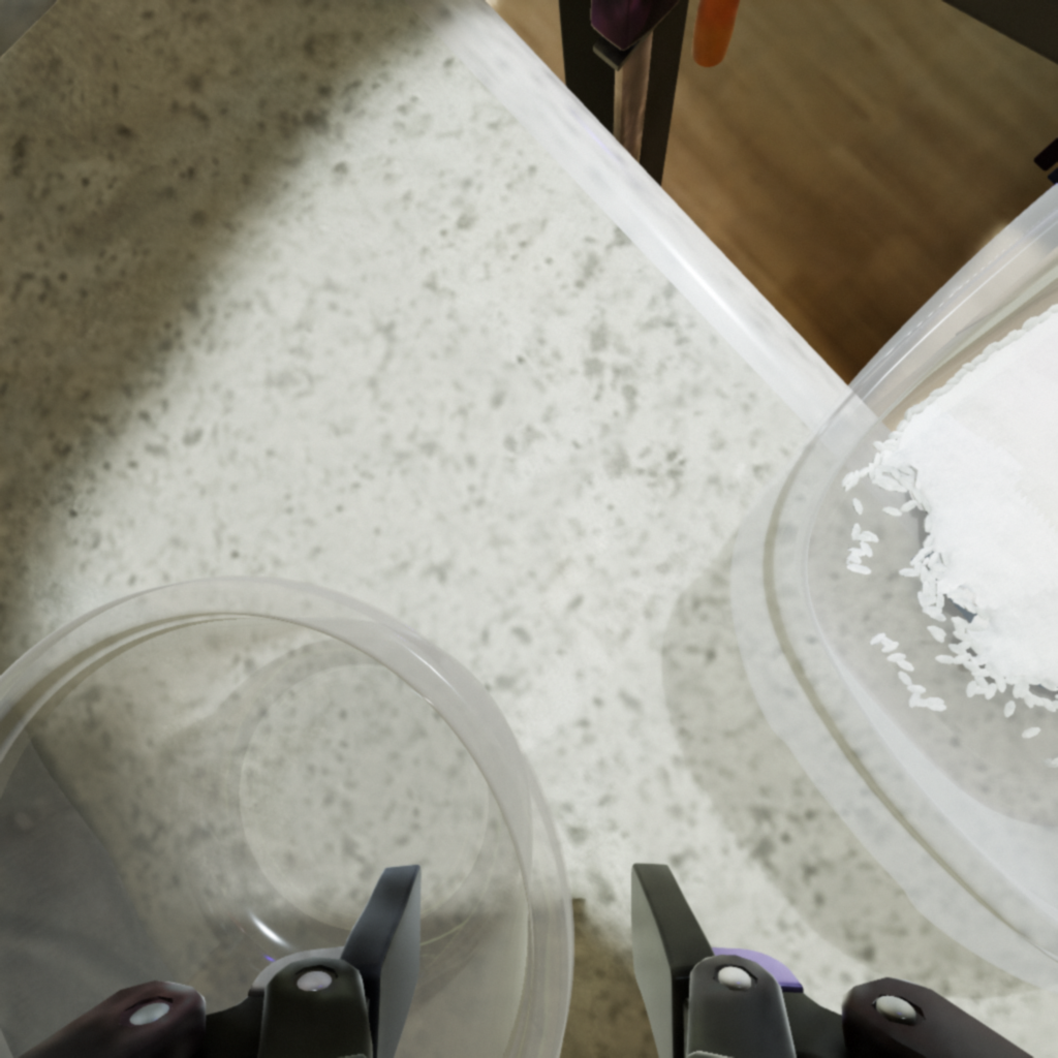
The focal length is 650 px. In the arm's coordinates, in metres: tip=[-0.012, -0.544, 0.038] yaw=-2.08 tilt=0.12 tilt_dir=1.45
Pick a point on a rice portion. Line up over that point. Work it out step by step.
Rice portion: at (1024, 640)
Spot straight below the gripper: (529, 886)
Error right in the picture ≈ 0.128 m
Error up in the picture ≈ 0.050 m
Picture right, in the arm's axes = (cos(yaw), sin(yaw)) = (cos(-2.08), sin(-2.08)) = (-0.487, -0.873)
Picture up, in the arm's axes = (-sin(yaw), cos(yaw)) = (0.873, -0.487)
Move = error right * picture right + error up * picture up = 0.128 * (-0.487, -0.873) + 0.050 * (0.873, -0.487) = (-0.019, -0.136) m
New position = tip + move = (-0.012, -0.544) + (-0.019, -0.136) = (-0.031, -0.680) m
Distance to move = sqrt((-0.019)^2 + (-0.136)^2) = 0.137 m
Lined up before moving (within 0.02 m)? 0.137 >= 0.02, so no
